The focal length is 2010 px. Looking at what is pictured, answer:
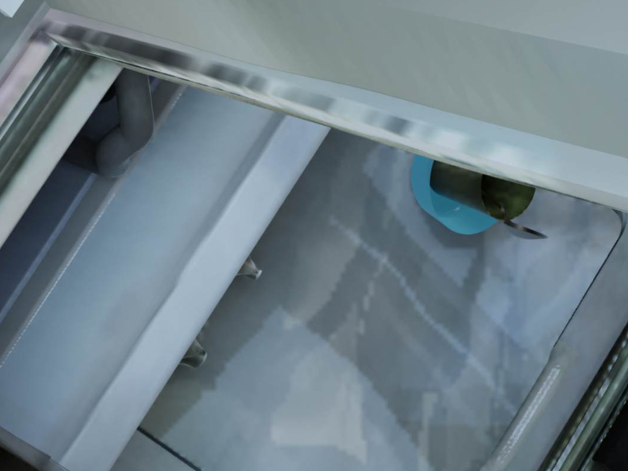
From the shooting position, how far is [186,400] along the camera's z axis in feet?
6.52

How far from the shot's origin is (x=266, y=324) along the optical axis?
201.9cm

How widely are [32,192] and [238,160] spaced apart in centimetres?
20.7

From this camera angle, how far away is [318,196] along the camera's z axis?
202.5 cm

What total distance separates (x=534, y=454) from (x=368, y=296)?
0.34 m

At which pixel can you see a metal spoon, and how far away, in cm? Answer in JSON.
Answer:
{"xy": [510, 227], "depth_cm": 200.4}

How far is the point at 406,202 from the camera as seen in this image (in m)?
2.08

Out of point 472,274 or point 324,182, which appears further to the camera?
point 472,274

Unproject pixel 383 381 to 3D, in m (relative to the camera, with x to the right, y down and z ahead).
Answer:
(0.073, 0.154, 2.117)

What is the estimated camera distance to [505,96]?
114.1 centimetres

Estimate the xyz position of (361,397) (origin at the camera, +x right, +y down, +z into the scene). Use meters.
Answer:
(0.050, 0.170, 2.106)

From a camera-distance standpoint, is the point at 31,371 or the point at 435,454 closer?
the point at 31,371

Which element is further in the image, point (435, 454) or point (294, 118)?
point (435, 454)

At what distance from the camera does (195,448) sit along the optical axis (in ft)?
6.59

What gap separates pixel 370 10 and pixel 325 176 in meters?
0.84

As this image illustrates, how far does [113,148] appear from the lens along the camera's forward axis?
70.05 inches

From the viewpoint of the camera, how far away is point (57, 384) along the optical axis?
5.777 feet

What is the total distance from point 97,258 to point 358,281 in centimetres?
34.4
